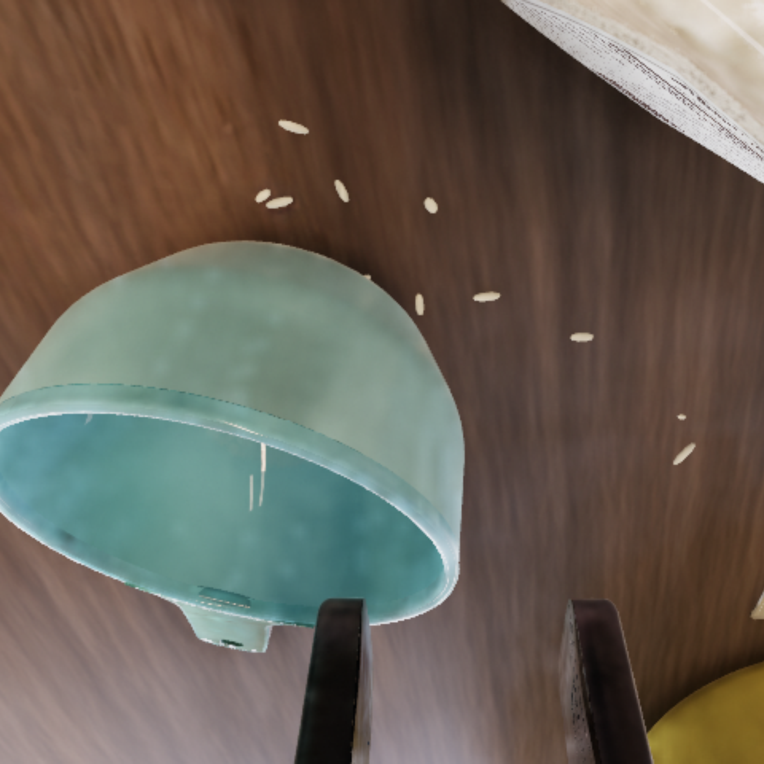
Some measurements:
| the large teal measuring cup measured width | 7.9 cm |
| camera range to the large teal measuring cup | 17.5 cm |
